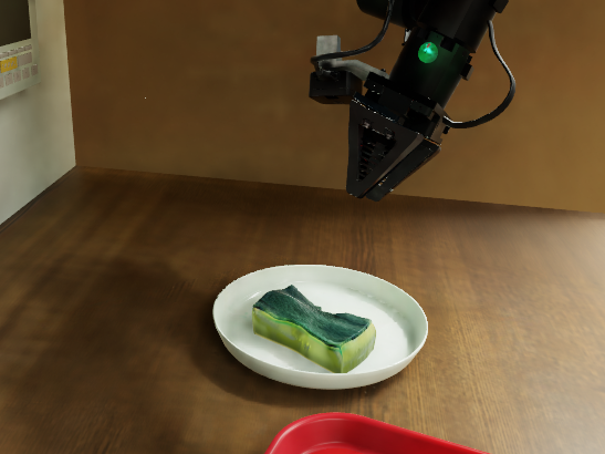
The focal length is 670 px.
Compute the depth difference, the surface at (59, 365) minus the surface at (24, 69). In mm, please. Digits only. -225
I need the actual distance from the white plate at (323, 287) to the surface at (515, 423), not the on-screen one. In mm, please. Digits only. 232
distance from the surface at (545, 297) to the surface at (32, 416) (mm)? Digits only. 490
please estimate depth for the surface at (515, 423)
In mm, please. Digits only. 488
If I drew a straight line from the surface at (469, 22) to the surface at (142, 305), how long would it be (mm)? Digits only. 377
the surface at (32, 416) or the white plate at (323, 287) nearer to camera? surface at (32, 416)
